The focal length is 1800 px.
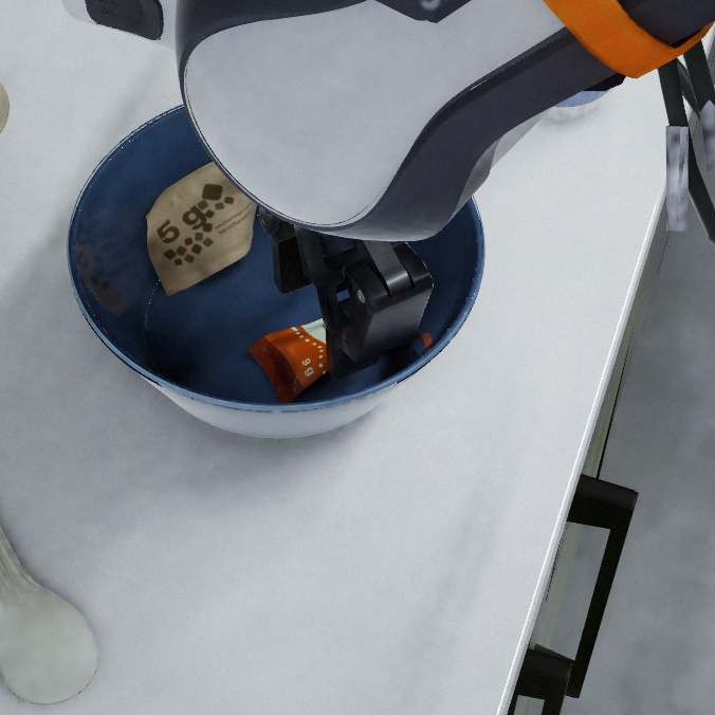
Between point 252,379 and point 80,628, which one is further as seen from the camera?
point 252,379

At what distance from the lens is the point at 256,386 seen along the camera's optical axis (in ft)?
2.595

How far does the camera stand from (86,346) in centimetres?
80.9

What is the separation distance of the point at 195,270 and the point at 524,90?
0.416 metres

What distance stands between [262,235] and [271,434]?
0.118m

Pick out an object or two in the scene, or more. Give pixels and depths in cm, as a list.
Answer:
- brown paper packet (209, 216): 81.8 cm
- red sauce packet (290, 359): 79.1 cm
- spoon (47, 653): 71.0 cm

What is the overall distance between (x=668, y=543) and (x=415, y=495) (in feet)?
3.351

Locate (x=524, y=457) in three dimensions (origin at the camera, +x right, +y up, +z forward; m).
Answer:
(0.072, -0.043, 0.780)

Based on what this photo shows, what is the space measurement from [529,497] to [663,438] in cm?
107.4

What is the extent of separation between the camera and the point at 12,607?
0.722 meters

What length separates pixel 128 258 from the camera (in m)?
0.805

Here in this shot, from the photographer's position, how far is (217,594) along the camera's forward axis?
0.736 m

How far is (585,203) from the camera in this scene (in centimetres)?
86.8

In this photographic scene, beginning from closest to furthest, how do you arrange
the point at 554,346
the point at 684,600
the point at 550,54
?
the point at 550,54 → the point at 554,346 → the point at 684,600

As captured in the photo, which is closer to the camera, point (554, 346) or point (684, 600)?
point (554, 346)

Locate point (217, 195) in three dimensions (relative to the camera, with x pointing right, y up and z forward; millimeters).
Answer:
(-64, 74, 819)

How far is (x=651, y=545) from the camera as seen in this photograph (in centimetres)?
174.1

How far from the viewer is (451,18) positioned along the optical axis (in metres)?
0.419
